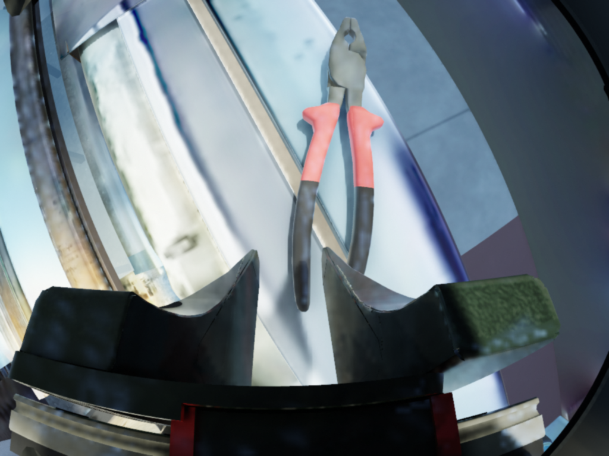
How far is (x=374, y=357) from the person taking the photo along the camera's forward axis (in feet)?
0.21

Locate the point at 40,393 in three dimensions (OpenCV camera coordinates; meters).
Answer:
(-0.737, 0.462, 0.549)

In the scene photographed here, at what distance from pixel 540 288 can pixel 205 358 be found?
0.07m

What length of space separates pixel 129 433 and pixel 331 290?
0.324ft

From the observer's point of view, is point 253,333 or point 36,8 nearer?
point 253,333

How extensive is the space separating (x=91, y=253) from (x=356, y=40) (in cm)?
58.9

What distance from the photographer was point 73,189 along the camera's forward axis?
0.54 metres

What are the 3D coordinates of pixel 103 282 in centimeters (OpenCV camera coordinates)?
(-39.0, 10.7, 50.8)

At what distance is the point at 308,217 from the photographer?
0.18 m

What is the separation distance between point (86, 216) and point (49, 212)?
0.09 metres

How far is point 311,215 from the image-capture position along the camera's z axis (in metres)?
0.18

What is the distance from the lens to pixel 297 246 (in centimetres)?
18.5

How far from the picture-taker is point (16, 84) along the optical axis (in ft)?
1.45

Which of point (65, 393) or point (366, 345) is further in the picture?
point (366, 345)

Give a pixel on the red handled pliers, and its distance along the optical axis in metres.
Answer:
(339, 72), 0.182 metres

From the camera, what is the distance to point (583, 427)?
0.027ft

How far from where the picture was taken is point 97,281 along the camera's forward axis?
495 mm

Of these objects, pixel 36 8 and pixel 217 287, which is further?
pixel 36 8

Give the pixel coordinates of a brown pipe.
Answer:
(69, 249)
